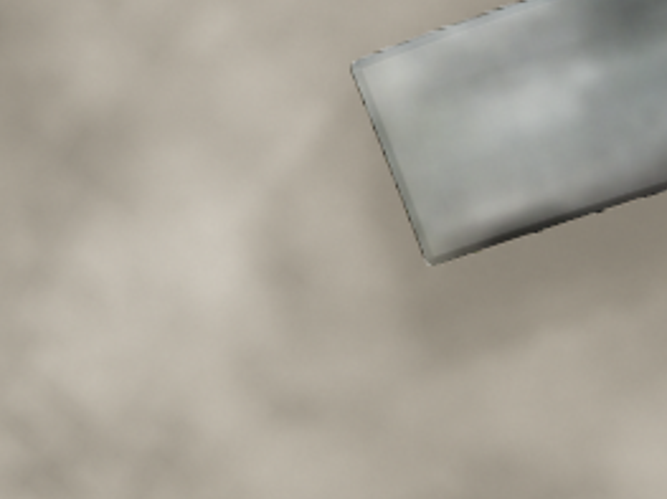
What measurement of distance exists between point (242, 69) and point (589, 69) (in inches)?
1.54

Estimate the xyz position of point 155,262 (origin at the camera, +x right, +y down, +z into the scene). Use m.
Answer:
(-0.021, 0.001, 0.094)

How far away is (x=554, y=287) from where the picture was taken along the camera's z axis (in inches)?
3.45

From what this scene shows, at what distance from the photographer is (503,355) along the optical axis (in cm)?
9.0

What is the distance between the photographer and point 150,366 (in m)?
0.097

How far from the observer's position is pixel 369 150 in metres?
0.087

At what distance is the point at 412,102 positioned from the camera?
68 mm

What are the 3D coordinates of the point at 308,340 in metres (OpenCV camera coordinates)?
(-0.003, 0.011, 0.093)

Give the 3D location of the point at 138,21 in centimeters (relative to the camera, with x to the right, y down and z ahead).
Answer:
(-2.2, -2.7, 8.7)

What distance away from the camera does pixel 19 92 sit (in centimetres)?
9.1

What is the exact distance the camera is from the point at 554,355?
0.294 feet

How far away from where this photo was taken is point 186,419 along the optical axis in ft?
0.321

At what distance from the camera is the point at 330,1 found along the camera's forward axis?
0.276 feet
